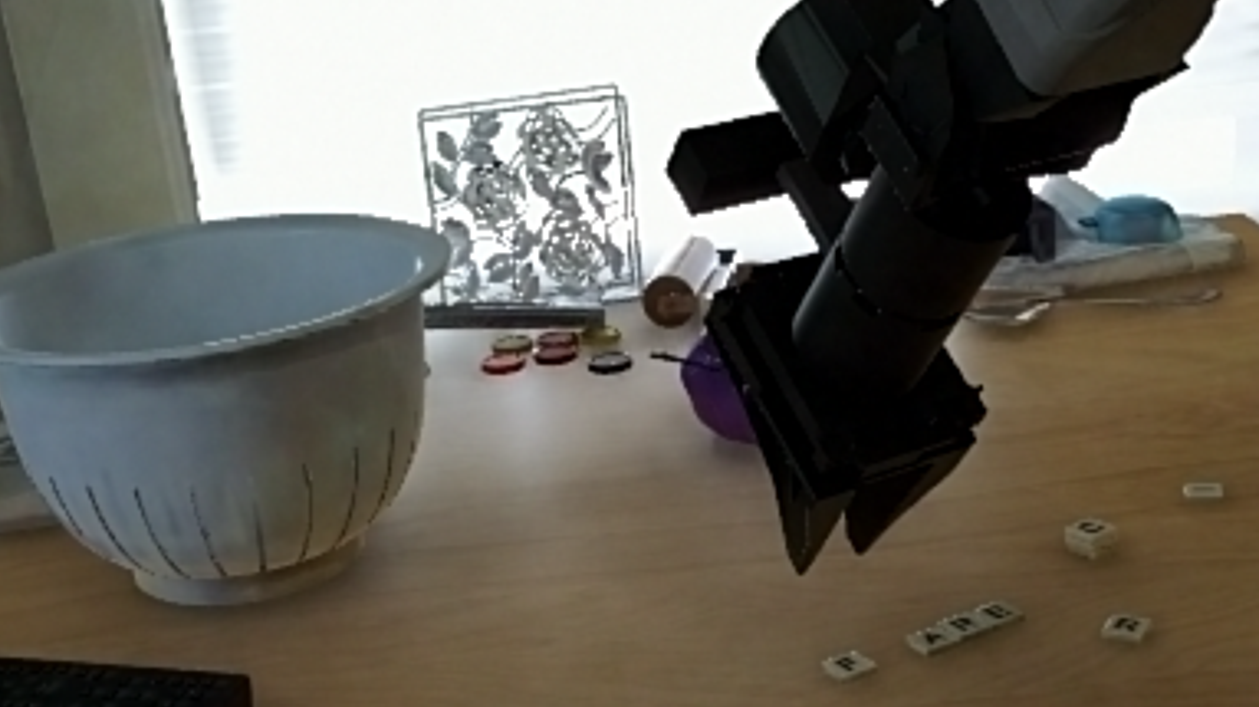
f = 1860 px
the white large bowl width, estimated - 20 centimetres
dist the white large bowl at (142, 333) to the wooden roller at (675, 294) - 42 centimetres
estimated depth of the metal rose napkin holder - 140 centimetres
